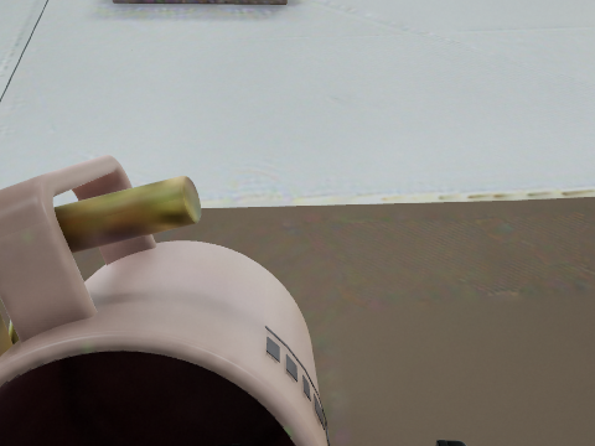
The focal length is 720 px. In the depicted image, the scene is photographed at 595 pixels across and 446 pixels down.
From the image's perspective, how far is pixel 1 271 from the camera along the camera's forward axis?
139 mm

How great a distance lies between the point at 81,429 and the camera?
8.74 inches

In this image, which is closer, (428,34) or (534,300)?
(534,300)

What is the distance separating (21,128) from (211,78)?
0.160 meters

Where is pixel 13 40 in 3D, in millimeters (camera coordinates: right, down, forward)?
(-263, -169, 683)

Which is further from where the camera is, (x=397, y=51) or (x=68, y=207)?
(x=397, y=51)

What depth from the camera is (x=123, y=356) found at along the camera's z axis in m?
0.223

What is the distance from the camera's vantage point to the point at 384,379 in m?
0.397

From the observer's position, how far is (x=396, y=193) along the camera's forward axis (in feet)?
1.702

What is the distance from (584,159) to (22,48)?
49.9 cm

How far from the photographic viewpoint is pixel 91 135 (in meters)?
0.571

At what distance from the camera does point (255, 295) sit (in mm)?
184

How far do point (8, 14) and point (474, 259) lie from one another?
1.722 ft

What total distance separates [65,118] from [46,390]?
42.1 centimetres

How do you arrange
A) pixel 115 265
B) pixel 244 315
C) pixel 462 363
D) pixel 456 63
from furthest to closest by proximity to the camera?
pixel 456 63, pixel 462 363, pixel 115 265, pixel 244 315

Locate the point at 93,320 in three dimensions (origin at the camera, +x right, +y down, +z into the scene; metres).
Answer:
(-0.038, 0.018, 0.139)

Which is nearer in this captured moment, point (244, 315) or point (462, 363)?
point (244, 315)

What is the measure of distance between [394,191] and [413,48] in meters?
0.215

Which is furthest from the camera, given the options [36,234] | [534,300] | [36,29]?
[36,29]

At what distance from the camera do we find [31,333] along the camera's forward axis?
14.2 centimetres

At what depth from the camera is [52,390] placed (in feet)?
0.691

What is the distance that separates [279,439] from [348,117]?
15.90 inches

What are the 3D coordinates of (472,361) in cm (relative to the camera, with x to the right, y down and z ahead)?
(9.9, 7.8, 40.6)
